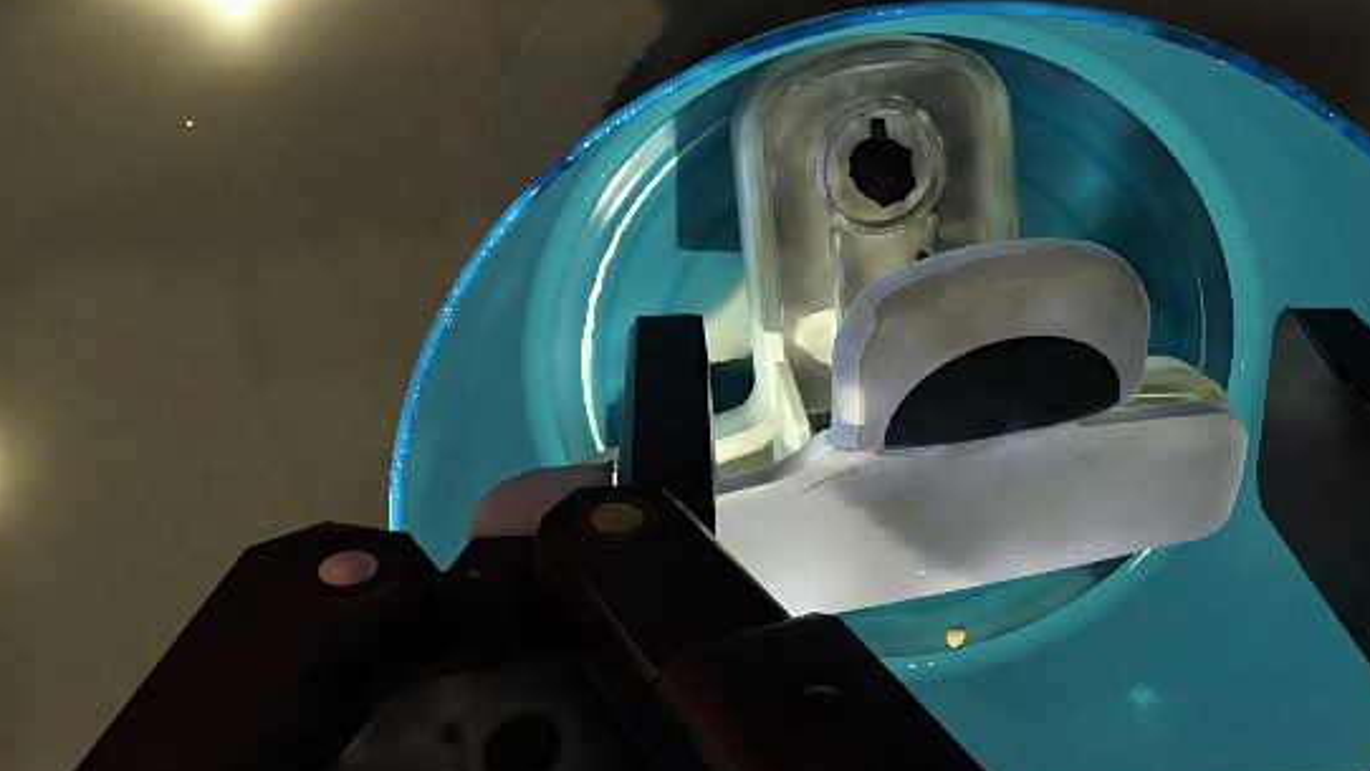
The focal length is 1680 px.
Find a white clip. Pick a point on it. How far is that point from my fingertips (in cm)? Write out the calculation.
Where the fingertips would meet: at (977, 377), depth ≈ 16.9 cm
White clip: at (941, 332), depth ≈ 16.1 cm
Ahead = object depth - fingertip depth = 16.1 - 16.9 = -0.8 cm
Right of the fingertips ≈ -0.5 cm
Down from the fingertips ≈ -0.5 cm
Straight-line distance = sqrt(ahead^2 + right^2 + down^2) = sqrt((-0.8)^2 + (-0.5)^2 + (-0.5)^2) = 1.1 cm
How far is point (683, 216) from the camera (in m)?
0.215
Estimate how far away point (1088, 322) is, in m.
0.164
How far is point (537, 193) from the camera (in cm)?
16.6
